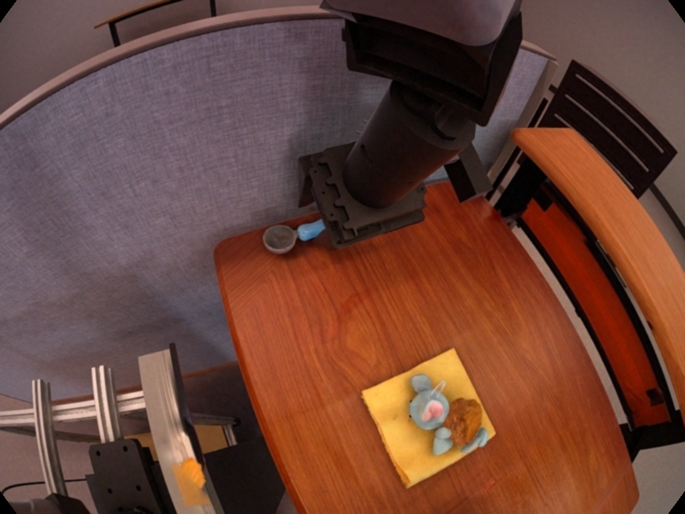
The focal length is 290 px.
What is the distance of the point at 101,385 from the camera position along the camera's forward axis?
0.202m

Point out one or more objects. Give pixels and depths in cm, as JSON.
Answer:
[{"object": "scoop", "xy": [277, 239], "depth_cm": 31.9}]

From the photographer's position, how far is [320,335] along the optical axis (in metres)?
0.269

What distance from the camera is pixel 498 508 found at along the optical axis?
17.7 cm

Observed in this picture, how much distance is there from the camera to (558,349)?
0.273m

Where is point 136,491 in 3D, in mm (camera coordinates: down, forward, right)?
(215, 149, -189)

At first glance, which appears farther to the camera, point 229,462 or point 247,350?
point 229,462

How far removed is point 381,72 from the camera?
124 mm

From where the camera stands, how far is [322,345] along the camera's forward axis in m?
0.264

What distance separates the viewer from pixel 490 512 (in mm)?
175

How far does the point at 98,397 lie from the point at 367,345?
294 millimetres

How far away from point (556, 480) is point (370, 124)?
403 millimetres

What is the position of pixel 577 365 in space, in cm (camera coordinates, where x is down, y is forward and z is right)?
(14.0, 26.1, 30.3)

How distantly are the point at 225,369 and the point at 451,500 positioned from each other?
31.02 inches

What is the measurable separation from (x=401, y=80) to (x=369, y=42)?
2.6 cm

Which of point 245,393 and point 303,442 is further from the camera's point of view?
point 245,393

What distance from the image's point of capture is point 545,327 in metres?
0.288
